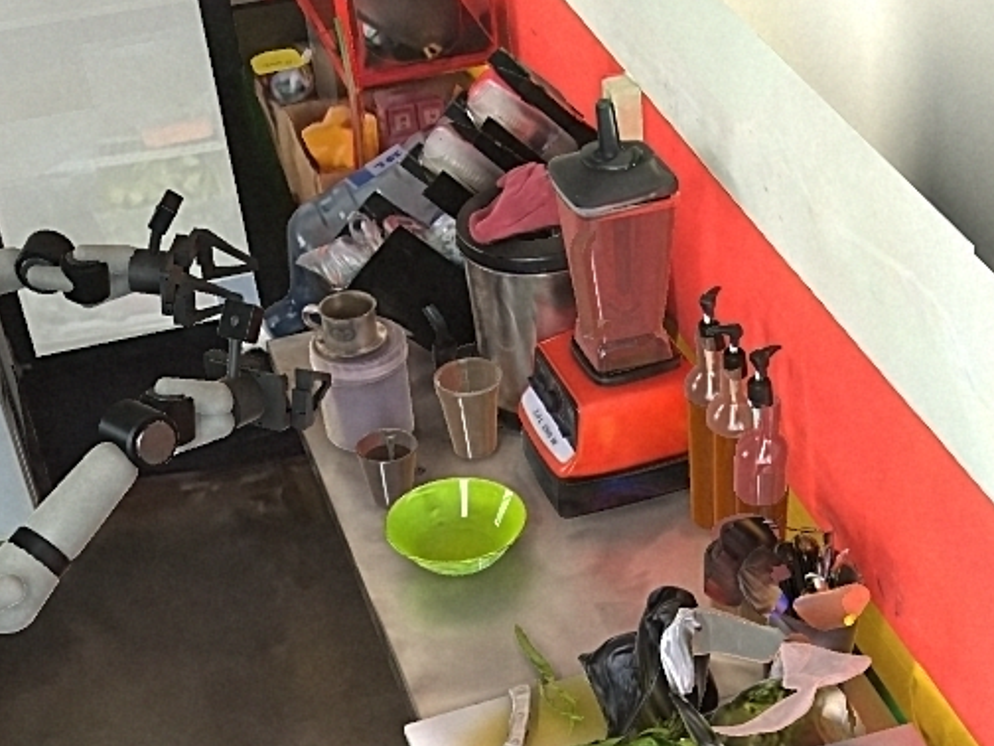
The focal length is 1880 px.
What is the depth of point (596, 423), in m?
2.383
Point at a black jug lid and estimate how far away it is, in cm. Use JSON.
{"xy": [606, 196], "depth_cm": 222.9}
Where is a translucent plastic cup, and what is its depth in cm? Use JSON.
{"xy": [462, 379], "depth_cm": 255.1}
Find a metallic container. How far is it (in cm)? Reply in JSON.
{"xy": [352, 334], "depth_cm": 247.7}
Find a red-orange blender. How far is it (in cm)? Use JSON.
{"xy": [598, 417], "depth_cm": 237.9}
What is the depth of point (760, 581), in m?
2.009
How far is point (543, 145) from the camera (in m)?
2.636
